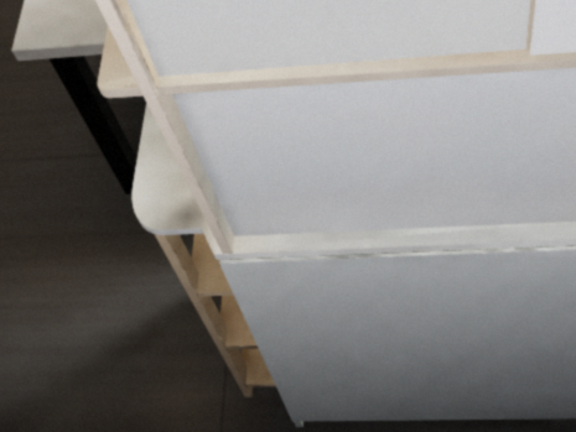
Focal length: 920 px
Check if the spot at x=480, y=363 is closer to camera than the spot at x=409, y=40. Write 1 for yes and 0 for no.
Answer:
0
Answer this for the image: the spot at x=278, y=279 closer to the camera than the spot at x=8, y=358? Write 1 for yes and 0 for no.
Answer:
1
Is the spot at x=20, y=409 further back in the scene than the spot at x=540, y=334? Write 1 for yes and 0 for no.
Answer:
1
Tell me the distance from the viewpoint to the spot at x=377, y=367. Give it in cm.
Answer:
115.2
